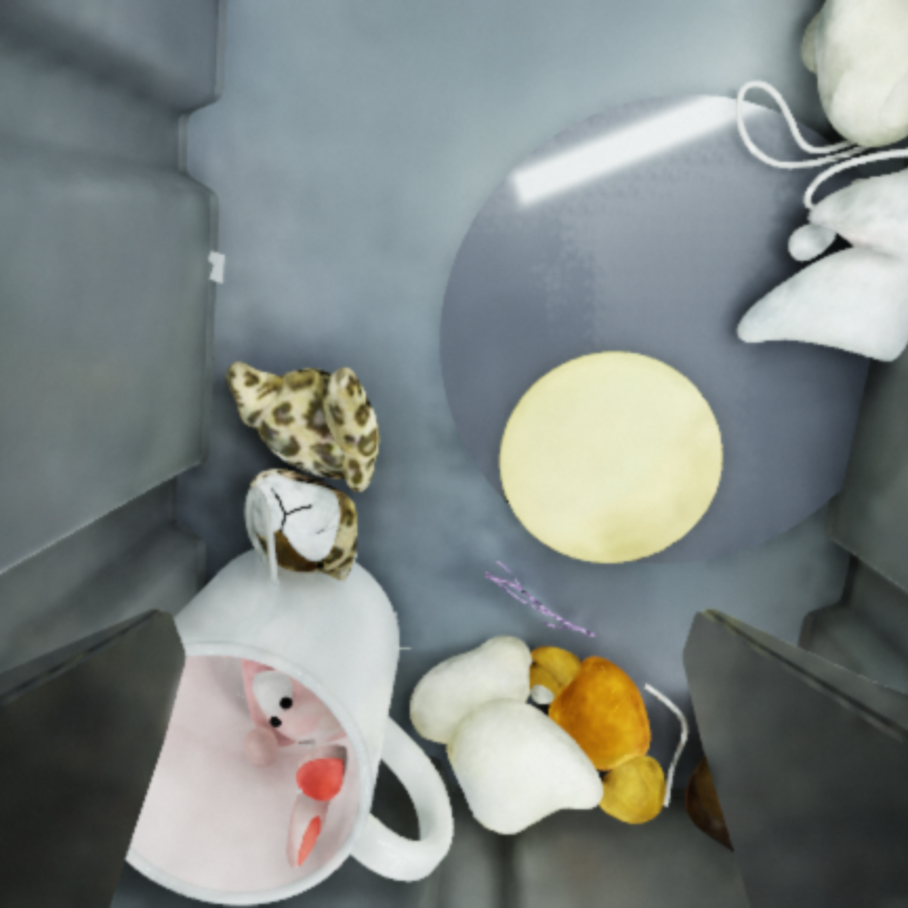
Query: The yellow orange plush toy near (612,719), left of the hand or right of it? Answer in a sentence.
Result: From the hand's current position, the yellow orange plush toy near (612,719) is to the right.
Query: Is the leopard print plush toy near (316,425) on the gripper's line, within 35 mm? Reply YES or NO.
Result: NO.
Query: Please check if the fingers are aligned to the cream plush bear near (898,89) within 50 mm. Reply YES or NO.
Result: NO.
Query: Along the approach vector, what's the offset from the TCP to the yellow orange plush toy near (612,719)? Answer in a sentence.
Result: In the pointing direction, the distance still to close between the jaws and the yellow orange plush toy near (612,719) is 69 mm.
Query: Along the gripper's forward direction, how far do the fingertips have left to the cream plush bear near (898,89)? Answer in a sentence.
Result: The along-axis distance from the fingertips to the cream plush bear near (898,89) works out to 160 mm.
